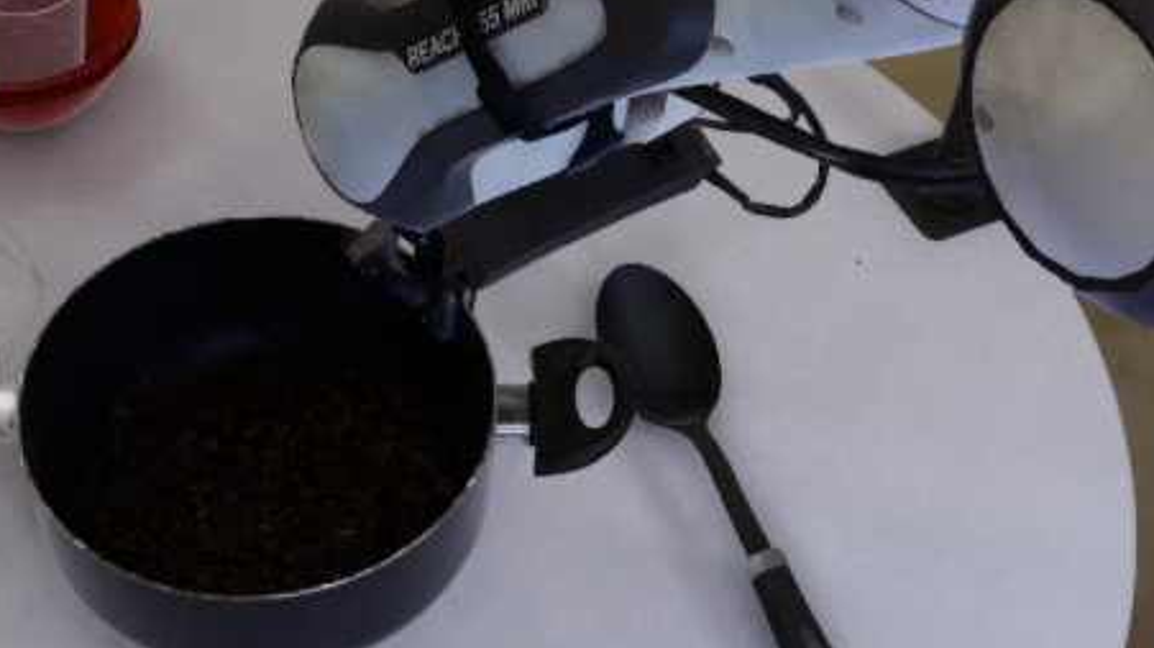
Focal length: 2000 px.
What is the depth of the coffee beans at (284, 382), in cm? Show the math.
Physical size ≈ 3.9 cm
Opposite edges: (264, 417), (298, 361)
Size in pixels = √((298 - 264)² + (417 - 361)²) = 66 px
Depth = focal length × physical size / size in pixels = 2000 × 3.9 / 66 = 118.2 cm
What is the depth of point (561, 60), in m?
0.658
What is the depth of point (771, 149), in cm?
136.0
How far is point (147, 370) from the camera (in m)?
1.136
